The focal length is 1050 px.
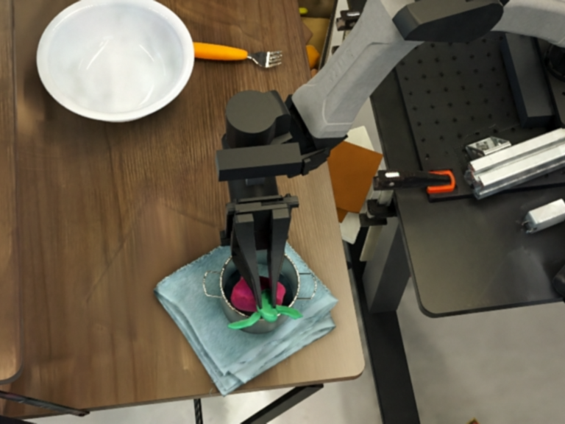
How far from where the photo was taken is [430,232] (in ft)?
4.45

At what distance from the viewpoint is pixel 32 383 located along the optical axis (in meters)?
1.27

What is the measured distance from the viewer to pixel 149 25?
147.2 centimetres

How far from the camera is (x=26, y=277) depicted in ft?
4.36

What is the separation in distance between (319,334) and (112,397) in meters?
0.26

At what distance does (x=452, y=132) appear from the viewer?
141.8 centimetres

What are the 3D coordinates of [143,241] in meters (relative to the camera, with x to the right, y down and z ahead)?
(-0.180, 0.038, 1.363)

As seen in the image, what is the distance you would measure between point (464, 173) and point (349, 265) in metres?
0.71

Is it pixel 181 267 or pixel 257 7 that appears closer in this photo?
pixel 181 267

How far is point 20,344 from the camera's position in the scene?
1.15m

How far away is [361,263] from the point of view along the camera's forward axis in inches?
81.64

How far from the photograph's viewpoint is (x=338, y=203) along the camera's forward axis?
200.5 centimetres

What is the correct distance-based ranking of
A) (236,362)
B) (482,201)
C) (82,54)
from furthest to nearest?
(82,54) → (482,201) → (236,362)

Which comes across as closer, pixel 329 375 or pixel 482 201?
pixel 329 375

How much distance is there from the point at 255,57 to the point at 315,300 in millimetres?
393

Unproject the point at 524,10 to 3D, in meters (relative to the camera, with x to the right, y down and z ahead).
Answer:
(0.276, -0.229, 1.187)

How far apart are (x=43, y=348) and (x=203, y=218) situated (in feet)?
0.87
